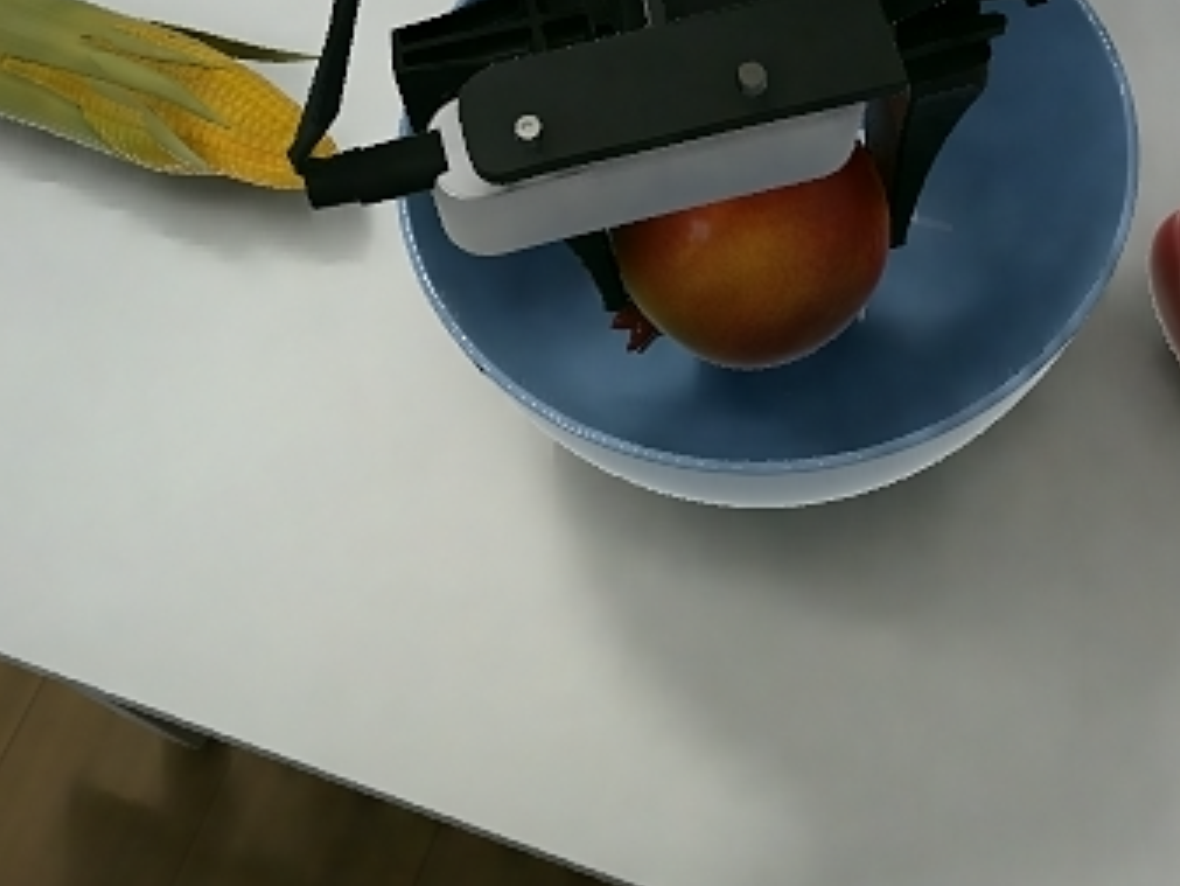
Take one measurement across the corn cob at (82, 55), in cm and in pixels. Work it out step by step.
Physical span ≈ 4.8 cm
Edge pixels: (61, 136), (97, 3)
Span in the image = sqrt((97 - 61)^2 + (136 - 3)^2) = 138 px
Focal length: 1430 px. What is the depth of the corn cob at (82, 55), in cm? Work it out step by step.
Distance from the camera = focal length * physical span / span in the image = 1430 * 4.8 / 138 = 49.7 cm
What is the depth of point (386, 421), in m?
0.467
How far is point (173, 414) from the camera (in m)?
0.473
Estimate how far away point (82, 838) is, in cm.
117.0
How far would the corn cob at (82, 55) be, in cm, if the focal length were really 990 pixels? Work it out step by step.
Distance from the camera = focal length * physical span / span in the image = 990 * 4.8 / 138 = 34.4 cm
